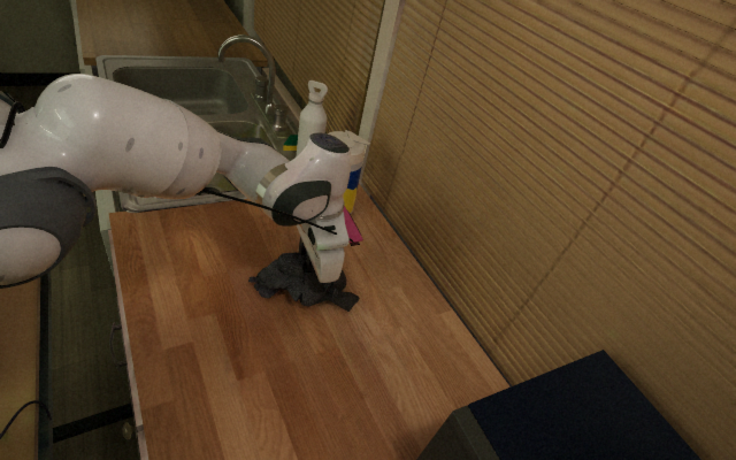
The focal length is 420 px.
The camera sees the dark grey cloth at (296,280) at a depth of 86.9 cm.
The z-distance from the camera to the surface at (330,404) is 74.6 cm.
The surface at (412,400) and the dark grey cloth at (296,280) sit about 32.6 cm from each other.
In this photo, of the surface at (82,15) and the surface at (412,400), the one closer to the camera is the surface at (412,400).
Between the surface at (69,108) and the surface at (189,222), the one that comes first in depth is the surface at (69,108).
Looking through the camera, the surface at (342,293) is about 91.6 cm away.
The surface at (418,250) has a depth from the camera of 109.7 cm.
